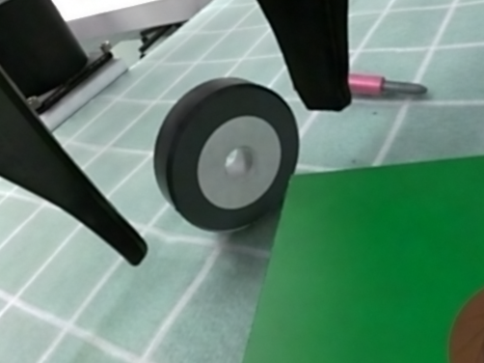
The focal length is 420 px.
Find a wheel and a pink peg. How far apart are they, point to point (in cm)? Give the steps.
Wheel: at (243, 122), depth ≈ 13.2 cm
Pink peg: at (359, 83), depth ≈ 18.7 cm
Difference across the image ≈ 5.7 cm
Depth difference = 18.7 - 13.2 = 5.5 cm
Total distance = sqrt(difference across the image^2 + depth difference^2) = sqrt(5.7^2 + 5.5^2) = 7.9 cm
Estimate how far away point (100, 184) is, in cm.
21.1
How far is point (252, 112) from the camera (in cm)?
13.2
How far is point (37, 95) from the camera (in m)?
0.292
